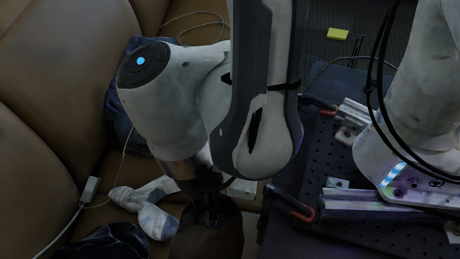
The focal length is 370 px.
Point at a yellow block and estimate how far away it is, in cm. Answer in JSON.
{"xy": [339, 33], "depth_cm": 209.8}
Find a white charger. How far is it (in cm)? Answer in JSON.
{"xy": [84, 197], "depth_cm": 102.3}
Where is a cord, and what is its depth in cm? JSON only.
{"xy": [357, 57], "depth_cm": 85.9}
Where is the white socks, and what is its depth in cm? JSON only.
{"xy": [151, 216], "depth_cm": 96.8}
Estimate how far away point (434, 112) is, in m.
0.496
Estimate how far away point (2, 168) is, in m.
0.749
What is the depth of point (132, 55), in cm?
41.7
